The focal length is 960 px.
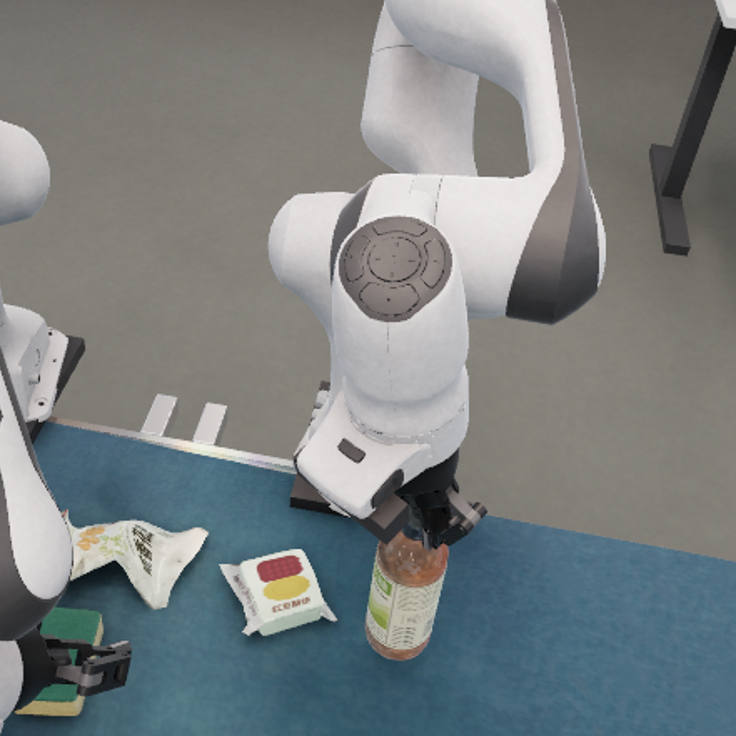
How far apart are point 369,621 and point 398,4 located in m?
0.561

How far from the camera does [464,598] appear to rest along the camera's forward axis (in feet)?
3.572

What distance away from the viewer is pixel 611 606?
43.28 inches

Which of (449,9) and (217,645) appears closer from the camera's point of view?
(449,9)

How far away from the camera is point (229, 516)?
3.740 feet

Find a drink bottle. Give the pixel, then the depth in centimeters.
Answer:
(404,573), 85.1 centimeters

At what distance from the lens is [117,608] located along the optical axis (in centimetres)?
103.8

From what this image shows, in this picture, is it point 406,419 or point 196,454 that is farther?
point 196,454

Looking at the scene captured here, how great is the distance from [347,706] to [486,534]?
27.7 centimetres

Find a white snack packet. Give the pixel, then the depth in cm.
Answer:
(289, 603), 102.7 cm

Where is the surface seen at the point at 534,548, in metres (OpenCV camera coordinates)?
(0.197, 0.212, 1.148)

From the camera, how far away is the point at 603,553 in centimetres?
115.3

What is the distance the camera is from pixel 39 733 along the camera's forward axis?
3.057 feet

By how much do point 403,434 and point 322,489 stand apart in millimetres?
70

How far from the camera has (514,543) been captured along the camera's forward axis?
1.151 metres

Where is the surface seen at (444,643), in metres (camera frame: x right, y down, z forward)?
(0.082, 0.295, 1.045)

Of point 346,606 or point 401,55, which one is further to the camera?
point 346,606

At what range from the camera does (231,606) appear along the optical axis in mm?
1053

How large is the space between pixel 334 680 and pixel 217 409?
0.441m
